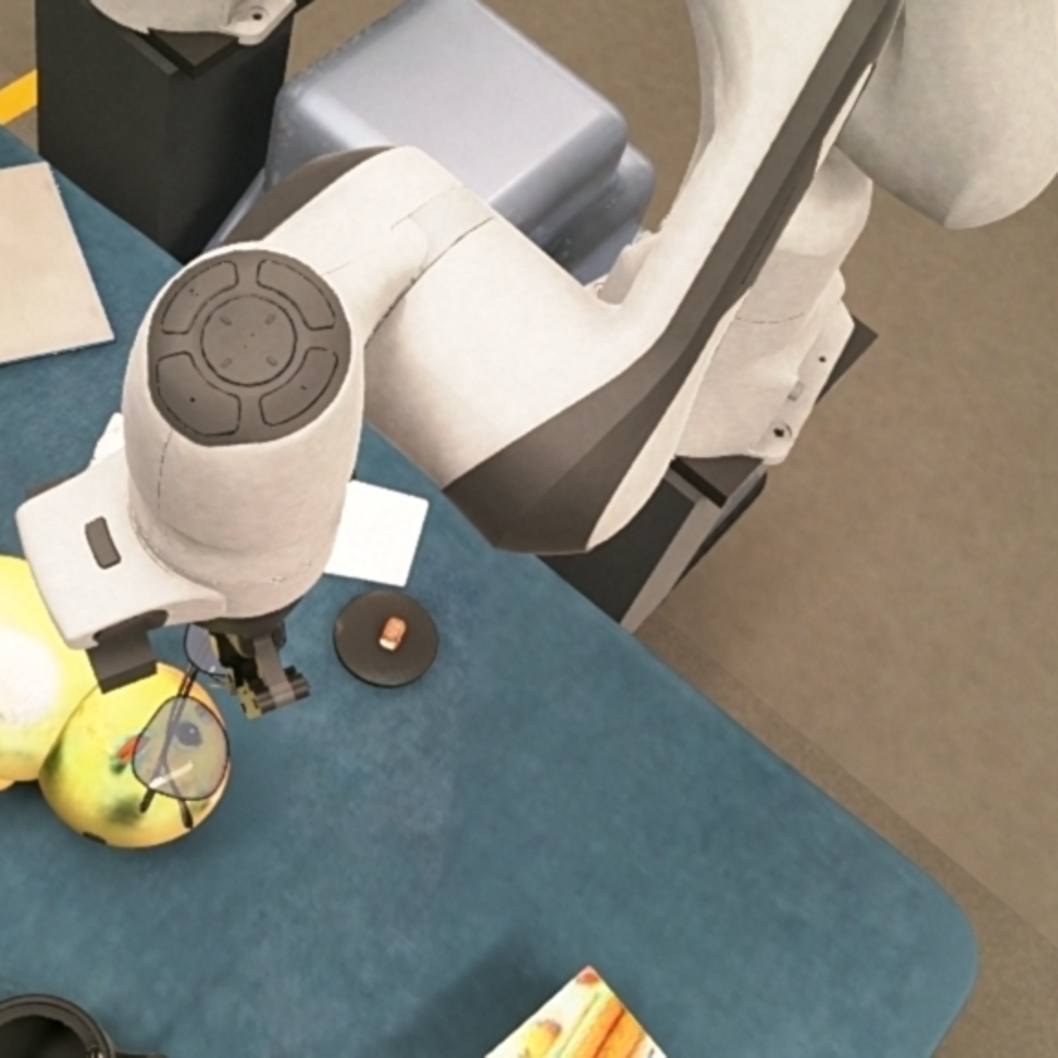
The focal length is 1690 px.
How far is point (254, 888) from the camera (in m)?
0.960
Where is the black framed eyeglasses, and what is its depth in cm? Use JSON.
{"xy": [199, 752], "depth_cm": 84.6}
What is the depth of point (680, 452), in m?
1.156
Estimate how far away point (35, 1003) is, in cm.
85.2
